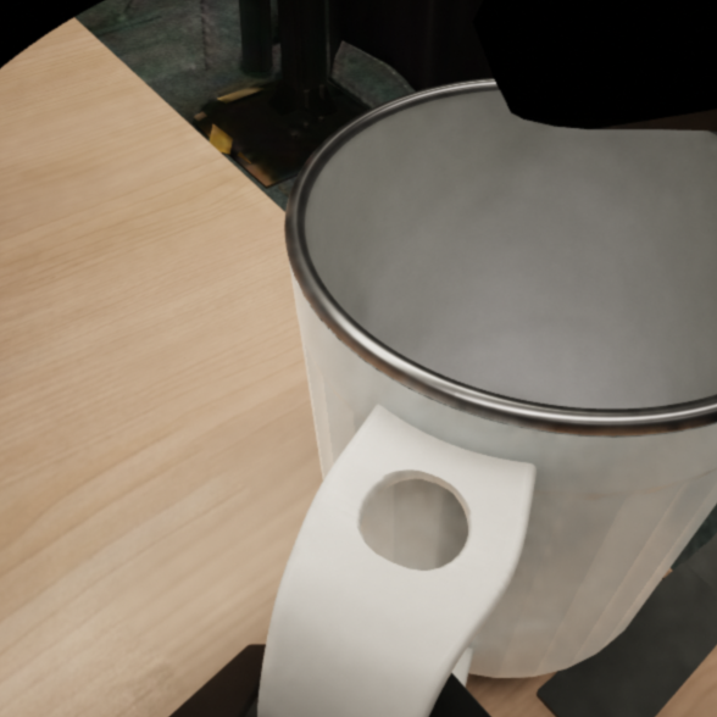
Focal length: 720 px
The estimated distance from the surface at x=153, y=165 to the surface at x=420, y=379 is 27.1 centimetres.
The depth of the surface at x=420, y=379 is 9.0 centimetres.
The range from the camera to the surface at x=371, y=95 is 168.2 centimetres.
Of the surface at x=64, y=60 and the surface at x=246, y=137, the one in front from the camera's view is the surface at x=64, y=60.
Of the surface at x=526, y=237 and the surface at x=105, y=488, the more distant from the viewpoint is the surface at x=105, y=488.
The surface at x=153, y=165 is at a depth of 32.5 centimetres.
